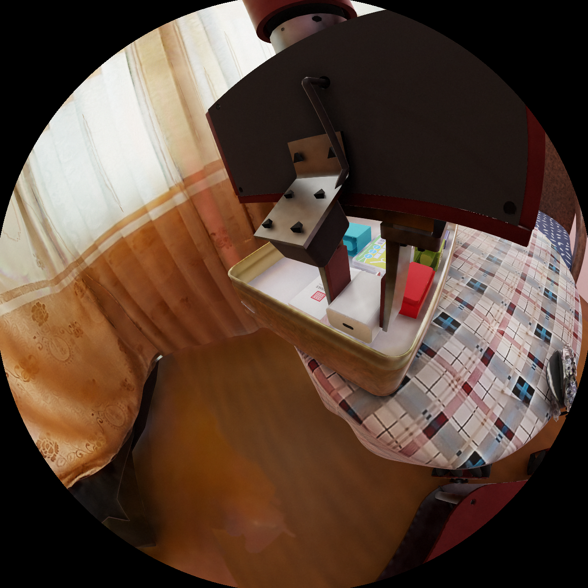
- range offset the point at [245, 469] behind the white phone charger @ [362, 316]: 15 inches.
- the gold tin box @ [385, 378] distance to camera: 5 inches.
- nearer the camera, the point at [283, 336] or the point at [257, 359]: The point at [283, 336].
